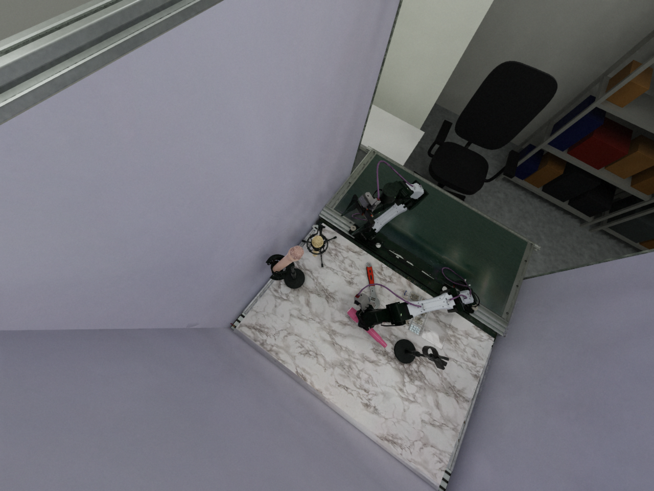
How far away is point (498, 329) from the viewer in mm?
1195

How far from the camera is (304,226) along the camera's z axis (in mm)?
1186

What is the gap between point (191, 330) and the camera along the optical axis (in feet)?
2.364

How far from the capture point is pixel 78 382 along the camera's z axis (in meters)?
0.288

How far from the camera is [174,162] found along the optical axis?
35.3cm

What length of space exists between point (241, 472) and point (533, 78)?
2.399 m

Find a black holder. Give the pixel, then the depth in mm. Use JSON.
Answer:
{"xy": [297, 279], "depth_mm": 1172}

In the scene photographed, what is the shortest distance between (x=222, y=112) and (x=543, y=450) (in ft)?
4.433

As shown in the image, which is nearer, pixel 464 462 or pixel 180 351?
pixel 180 351

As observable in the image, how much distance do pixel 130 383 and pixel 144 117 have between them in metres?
0.390

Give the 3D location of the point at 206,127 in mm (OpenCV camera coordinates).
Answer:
(-199, -194, 365)

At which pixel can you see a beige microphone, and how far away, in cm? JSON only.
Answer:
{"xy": [295, 257], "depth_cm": 77.6}

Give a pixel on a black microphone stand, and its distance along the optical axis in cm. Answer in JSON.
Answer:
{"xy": [407, 353], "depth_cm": 106.4}

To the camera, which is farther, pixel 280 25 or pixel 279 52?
pixel 279 52

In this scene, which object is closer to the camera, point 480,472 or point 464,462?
point 480,472

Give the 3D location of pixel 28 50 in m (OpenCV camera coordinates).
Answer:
(-0.250, -0.163, 0.186)

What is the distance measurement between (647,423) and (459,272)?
767mm

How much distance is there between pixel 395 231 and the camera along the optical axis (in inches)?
52.75

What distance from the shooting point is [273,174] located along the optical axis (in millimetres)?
629

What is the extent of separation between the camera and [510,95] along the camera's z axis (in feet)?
5.258
